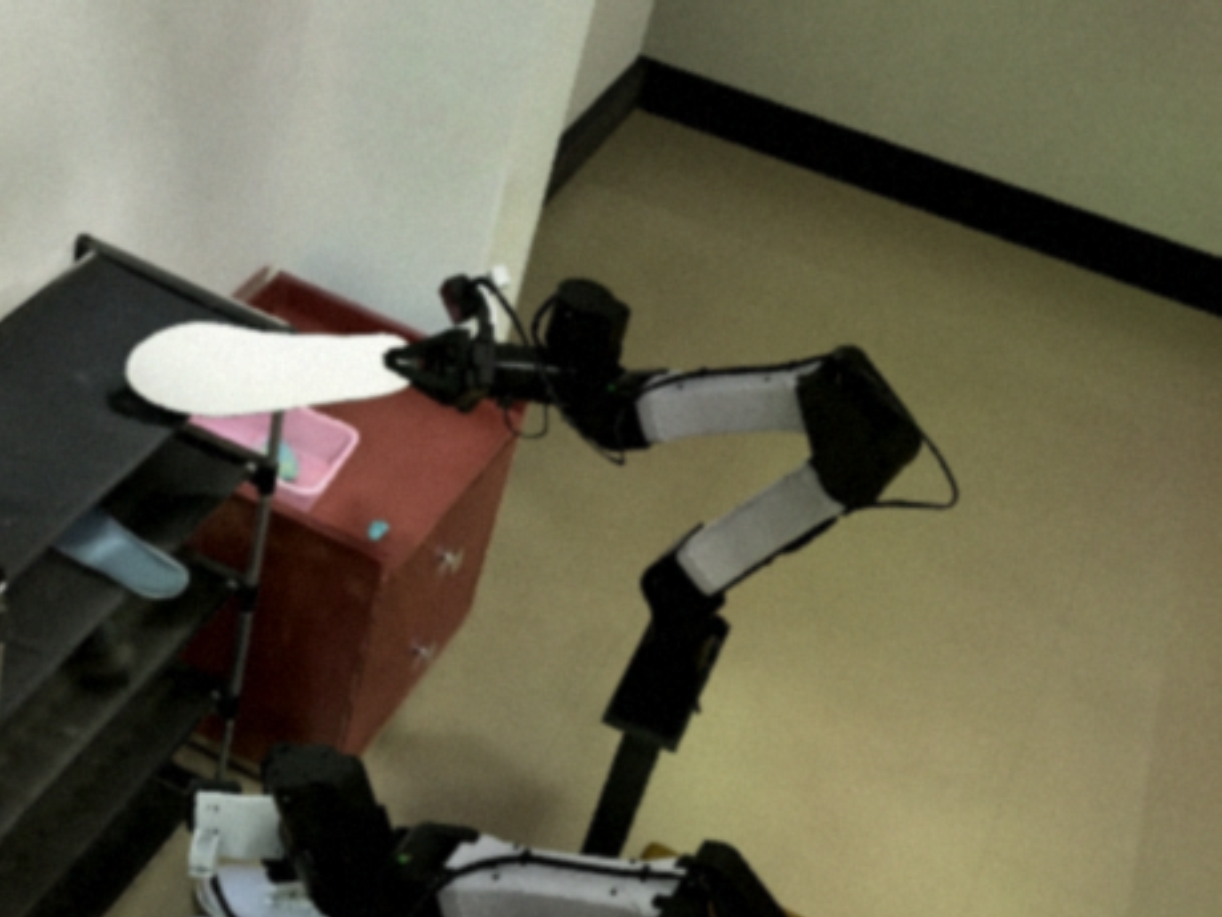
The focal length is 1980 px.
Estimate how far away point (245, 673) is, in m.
2.512
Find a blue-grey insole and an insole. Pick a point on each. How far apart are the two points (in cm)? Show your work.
Blue-grey insole: at (158, 570), depth ≈ 203.2 cm
Insole: at (213, 360), depth ≈ 190.3 cm
Difference in the image plane ≈ 21.5 cm
Depth difference = 203.2 - 190.3 = 12.9 cm
Total distance = √(difference in the image plane² + depth difference²) = √(21.5² + 12.9²) = 25.1 cm
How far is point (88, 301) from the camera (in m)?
2.078
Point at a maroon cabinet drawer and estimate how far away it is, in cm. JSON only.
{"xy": [431, 628], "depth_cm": 269.8}
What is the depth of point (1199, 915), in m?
2.730
